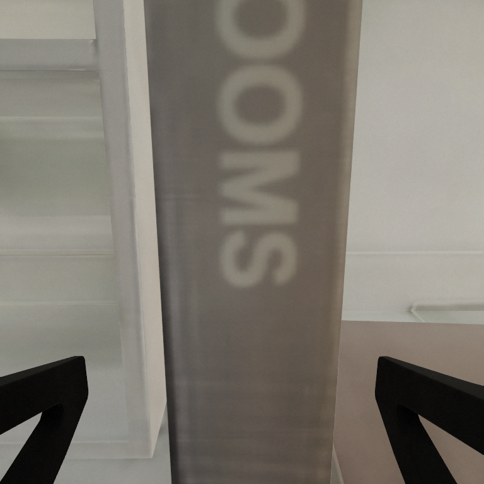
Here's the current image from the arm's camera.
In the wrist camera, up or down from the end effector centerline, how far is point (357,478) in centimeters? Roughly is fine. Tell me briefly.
Estimate: 6 centimetres down.

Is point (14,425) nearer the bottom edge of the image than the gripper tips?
Yes.

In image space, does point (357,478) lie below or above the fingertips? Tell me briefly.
Point (357,478) appears below the fingertips in the photo.

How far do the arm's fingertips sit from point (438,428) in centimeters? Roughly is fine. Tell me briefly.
Point (438,428) is 12 centimetres away.

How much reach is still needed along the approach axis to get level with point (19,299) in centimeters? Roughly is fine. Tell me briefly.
Close to 32 centimetres.

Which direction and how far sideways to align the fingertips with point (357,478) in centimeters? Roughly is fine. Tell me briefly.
5 centimetres right, more or less.

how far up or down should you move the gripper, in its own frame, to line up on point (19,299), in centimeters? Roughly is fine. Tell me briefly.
You'd move 11 centimetres down.

